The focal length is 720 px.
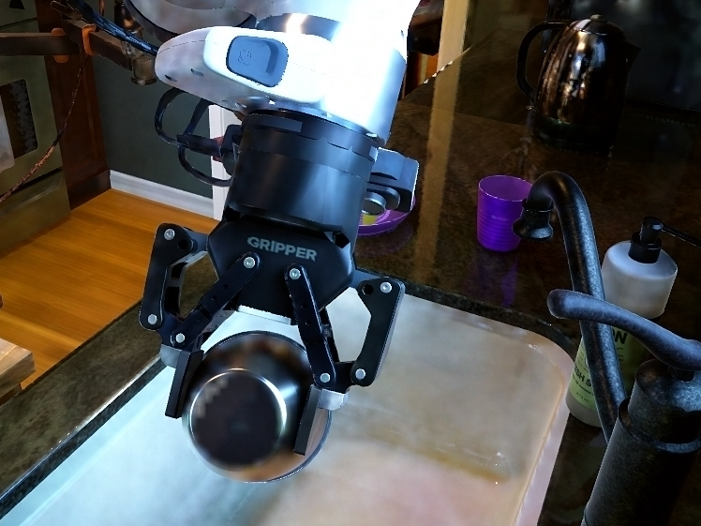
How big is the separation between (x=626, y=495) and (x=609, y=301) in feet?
0.77

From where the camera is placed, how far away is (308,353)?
0.38 metres

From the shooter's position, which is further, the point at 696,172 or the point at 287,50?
the point at 696,172

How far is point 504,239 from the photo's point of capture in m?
0.96

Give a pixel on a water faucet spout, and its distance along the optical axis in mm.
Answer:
(577,240), 519 mm

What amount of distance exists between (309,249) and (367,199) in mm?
86

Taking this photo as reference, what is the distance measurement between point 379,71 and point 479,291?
555 mm

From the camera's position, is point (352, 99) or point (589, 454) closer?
point (352, 99)

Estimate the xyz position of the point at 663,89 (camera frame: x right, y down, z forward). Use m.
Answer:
(0.646, -0.358, 1.477)

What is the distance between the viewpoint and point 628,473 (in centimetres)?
42.6

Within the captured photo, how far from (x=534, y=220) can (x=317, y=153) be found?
11.49 inches

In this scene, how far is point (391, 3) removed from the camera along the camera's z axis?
38.1 centimetres

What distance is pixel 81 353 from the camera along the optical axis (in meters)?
0.75

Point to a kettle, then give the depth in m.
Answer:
[591,82], 1.228 m

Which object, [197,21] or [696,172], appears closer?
[197,21]

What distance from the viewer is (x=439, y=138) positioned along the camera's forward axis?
4.314 ft

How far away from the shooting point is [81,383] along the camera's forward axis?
0.71m

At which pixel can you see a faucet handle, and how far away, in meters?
(572,303), 0.356 meters

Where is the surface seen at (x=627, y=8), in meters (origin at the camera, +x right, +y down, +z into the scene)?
(0.556, -0.509, 1.436)

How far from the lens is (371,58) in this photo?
369 millimetres
